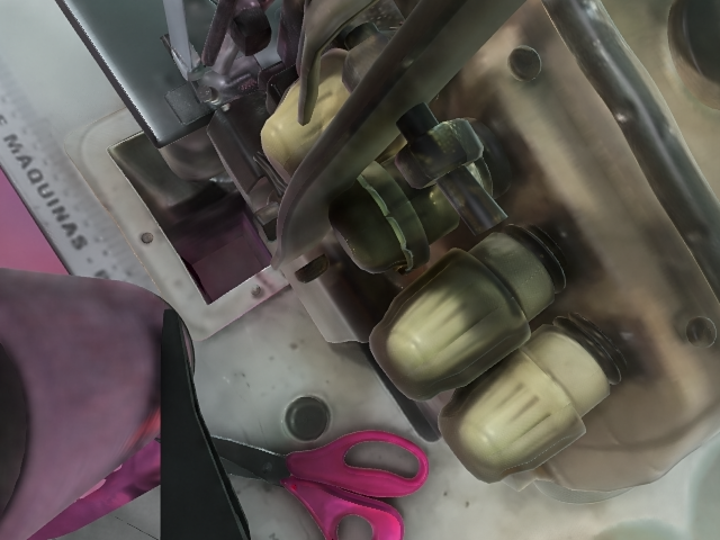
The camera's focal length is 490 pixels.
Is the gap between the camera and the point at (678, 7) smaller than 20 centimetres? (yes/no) Yes.
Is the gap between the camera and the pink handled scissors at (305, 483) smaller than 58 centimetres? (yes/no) Yes.
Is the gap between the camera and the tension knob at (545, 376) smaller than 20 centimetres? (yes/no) Yes.
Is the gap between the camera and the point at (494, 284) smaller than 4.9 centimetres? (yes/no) No.
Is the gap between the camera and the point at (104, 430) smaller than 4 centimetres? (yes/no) No.
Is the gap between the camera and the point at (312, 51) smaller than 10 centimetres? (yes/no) Yes.
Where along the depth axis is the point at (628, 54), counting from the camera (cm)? 8.6
